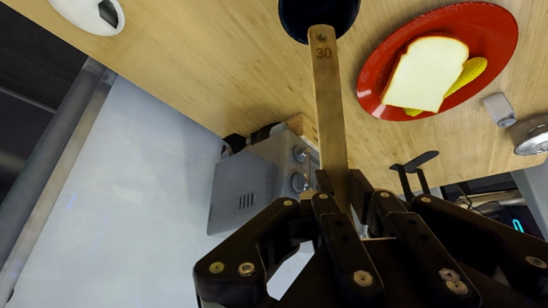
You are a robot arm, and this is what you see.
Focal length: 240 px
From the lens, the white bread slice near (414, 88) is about 42cm away.
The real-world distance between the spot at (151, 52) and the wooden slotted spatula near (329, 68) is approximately 36cm.
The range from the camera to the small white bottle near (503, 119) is 46cm.
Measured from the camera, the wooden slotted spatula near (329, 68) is 20cm away.
